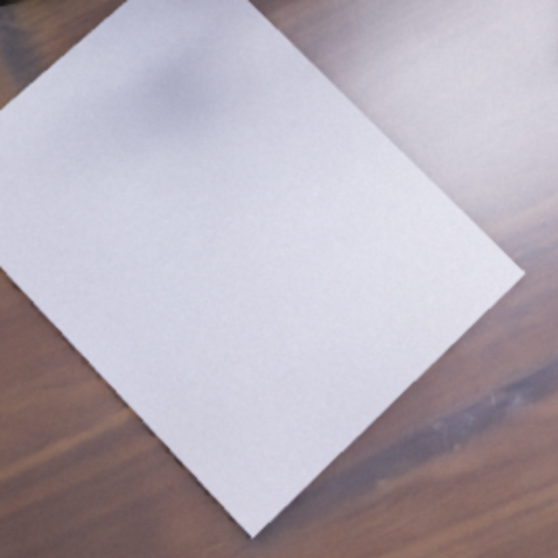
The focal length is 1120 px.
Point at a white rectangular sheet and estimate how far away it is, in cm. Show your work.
Position in the image: (202, 237)
Opposite edges: (58, 61), (389, 406)
Size in the image = √((389 − 58)² + (406 − 61)²) = 478 px
Actual size ≈ 27.9 cm
Depth = focal length × actual size / size in the image = 1120 × 27.9 / 478 = 65.4 cm
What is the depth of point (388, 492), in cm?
62.2
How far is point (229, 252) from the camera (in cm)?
64.5
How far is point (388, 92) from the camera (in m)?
0.667
